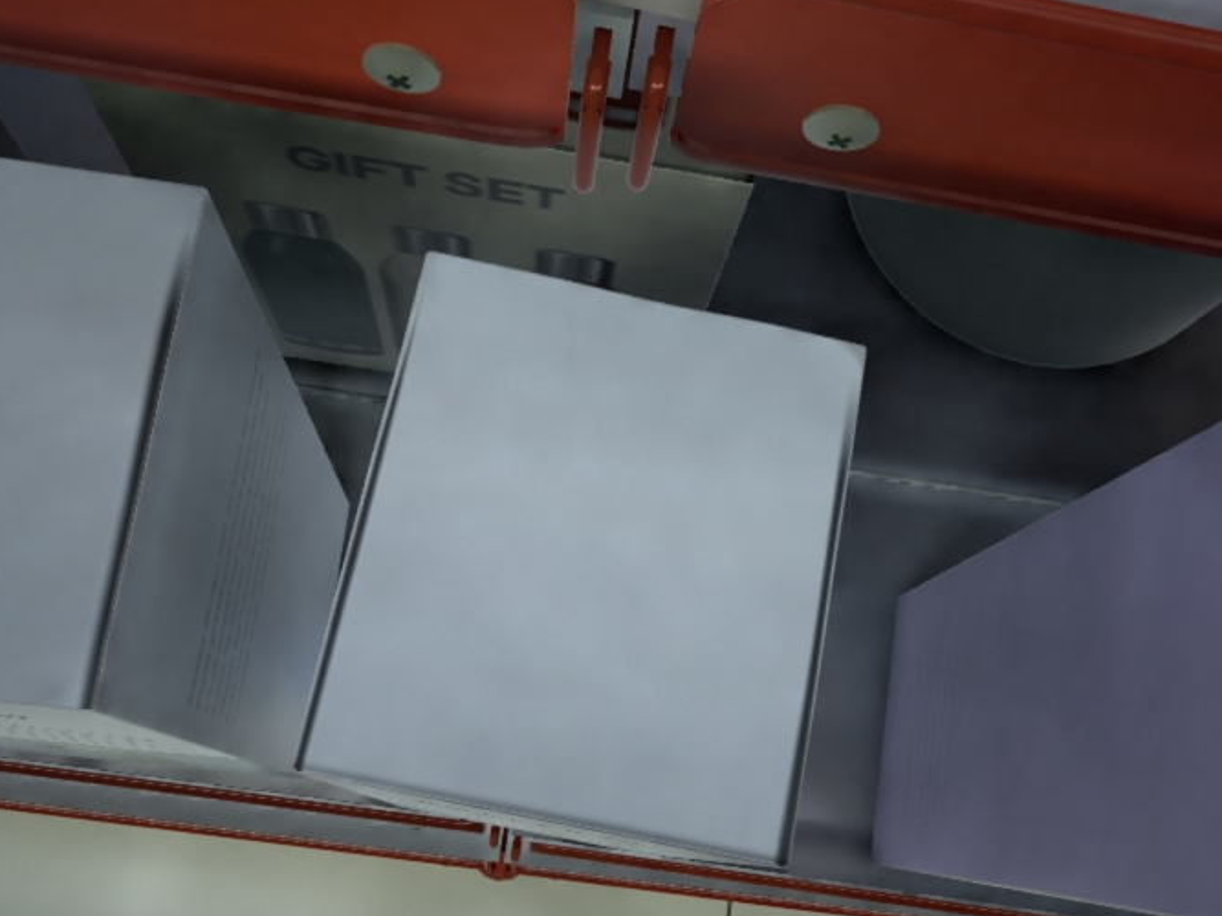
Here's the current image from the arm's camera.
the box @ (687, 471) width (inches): 3.5
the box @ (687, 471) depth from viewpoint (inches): 9.7
